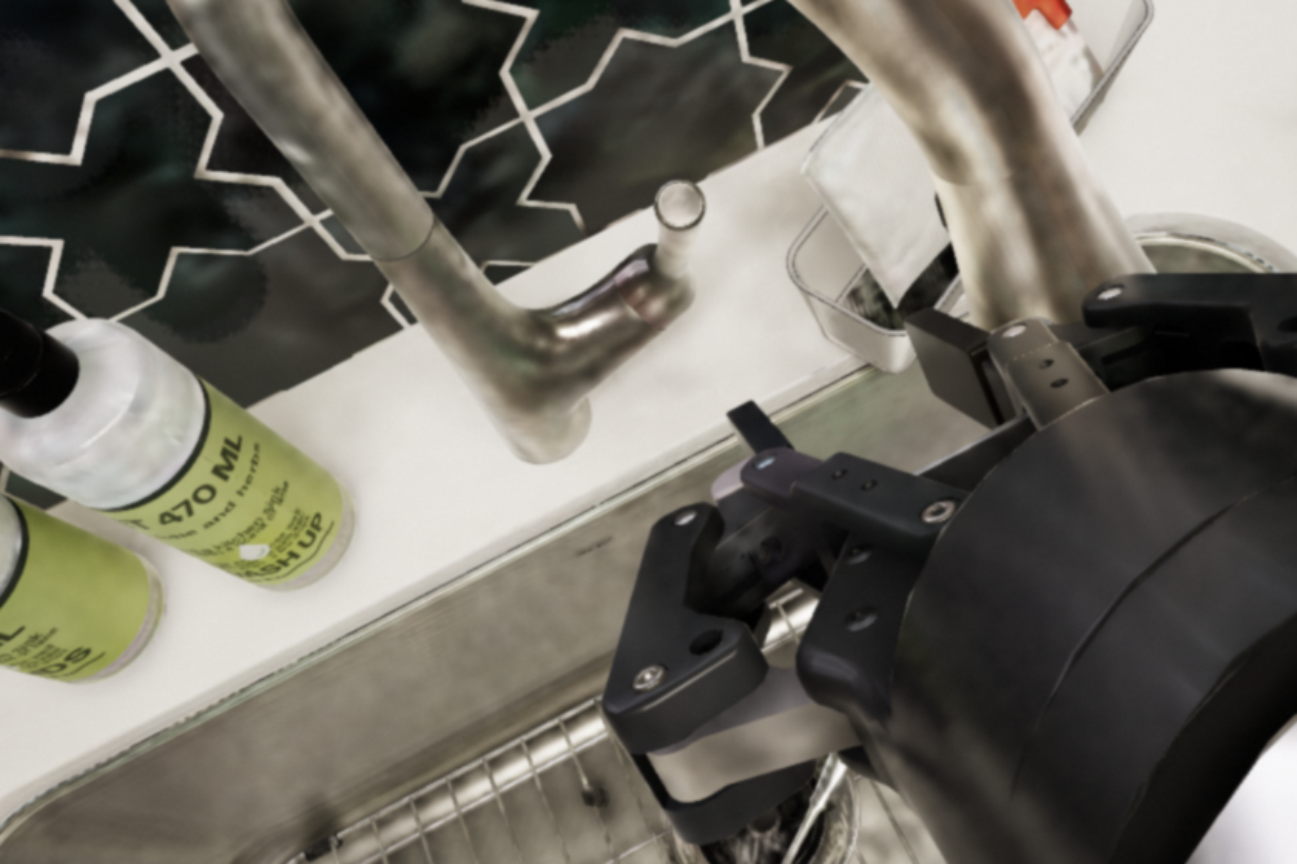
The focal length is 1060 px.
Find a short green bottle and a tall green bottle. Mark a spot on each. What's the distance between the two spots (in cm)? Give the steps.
Short green bottle: at (11, 580), depth ~ 43.3 cm
Tall green bottle: at (239, 475), depth ~ 43.3 cm
Offset across the image ~ 10.2 cm
Depth offset = 43.3 - 43.3 = 0.0 cm
Total distance = sqrt(offset across the image**2 + depth offset**2) = sqrt(10.2**2 + 0.0**2) = 10.2 cm
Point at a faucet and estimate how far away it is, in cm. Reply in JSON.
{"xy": [478, 341], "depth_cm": 43.4}
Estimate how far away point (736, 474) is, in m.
0.22
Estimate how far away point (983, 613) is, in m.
0.11
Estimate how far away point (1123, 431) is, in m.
0.11
